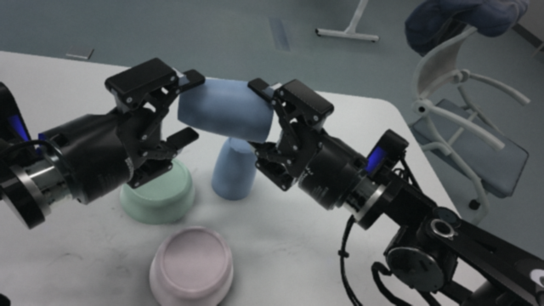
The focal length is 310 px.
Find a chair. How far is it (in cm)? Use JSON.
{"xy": [486, 147], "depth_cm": 140.4}
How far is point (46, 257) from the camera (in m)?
0.407
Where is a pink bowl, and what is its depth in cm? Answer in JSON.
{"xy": [183, 261], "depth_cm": 40.3}
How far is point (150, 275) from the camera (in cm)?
41.4
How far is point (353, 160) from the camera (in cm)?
33.0
